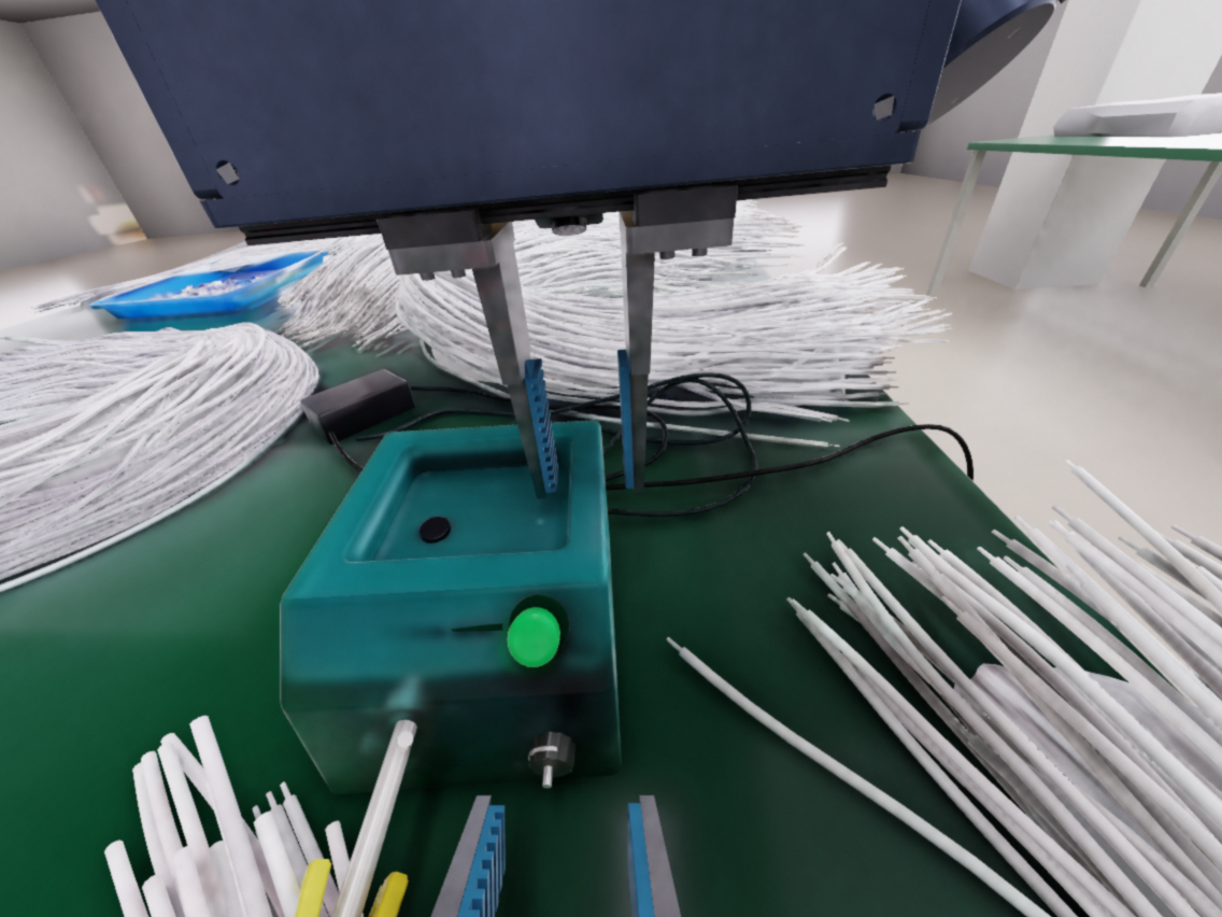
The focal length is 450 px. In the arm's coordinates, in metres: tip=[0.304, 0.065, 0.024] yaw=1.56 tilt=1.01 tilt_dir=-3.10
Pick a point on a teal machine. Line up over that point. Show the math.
Teal machine: at (443, 689)
Where the gripper would land: (579, 872)
Error right in the image: about -0.036 m
Error up in the image: about 0.031 m
Image right, in the arm's axes = (cos(yaw), sin(yaw)) = (cos(1.56), sin(1.56)) = (0.011, 1.000)
Image up, in the arm's axes = (-sin(yaw), cos(yaw)) = (-1.000, 0.011)
Move = error right * image right + error up * image up = -0.036 * (0.011, 1.000) + 0.031 * (-1.000, 0.011) = (-0.031, -0.036) m
New position = tip + move = (0.304, 0.065) + (-0.031, -0.036) = (0.273, 0.029) m
Length of the move = sqrt((-0.031)^2 + (-0.036)^2) = 0.048 m
Lined up to begin with (within 0.02 m)? 0.048 >= 0.02, so no
